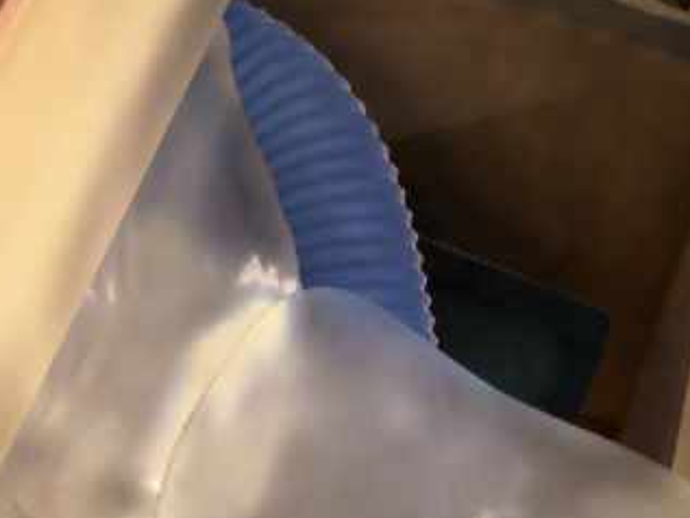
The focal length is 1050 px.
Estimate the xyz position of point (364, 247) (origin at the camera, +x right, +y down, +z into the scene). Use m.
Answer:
(0.003, -0.002, 0.187)

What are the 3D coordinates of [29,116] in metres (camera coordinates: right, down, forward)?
(-0.035, -0.016, 0.113)

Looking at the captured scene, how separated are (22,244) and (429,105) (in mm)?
132

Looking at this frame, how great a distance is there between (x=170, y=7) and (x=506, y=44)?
0.272ft

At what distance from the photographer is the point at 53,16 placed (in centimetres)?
11.0

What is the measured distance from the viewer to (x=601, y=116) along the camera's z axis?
0.712ft

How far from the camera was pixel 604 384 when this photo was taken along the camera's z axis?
34.1 cm

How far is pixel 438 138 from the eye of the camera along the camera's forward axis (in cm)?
25.1

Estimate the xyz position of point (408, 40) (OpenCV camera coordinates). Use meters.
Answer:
(0.013, -0.045, 0.221)

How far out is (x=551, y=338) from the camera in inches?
9.09

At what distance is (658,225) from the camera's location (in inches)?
9.61

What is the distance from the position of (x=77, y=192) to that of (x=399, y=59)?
4.23 inches

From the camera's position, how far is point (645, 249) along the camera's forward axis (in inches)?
10.07

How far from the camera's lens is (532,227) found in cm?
27.0

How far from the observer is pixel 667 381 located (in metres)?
0.19
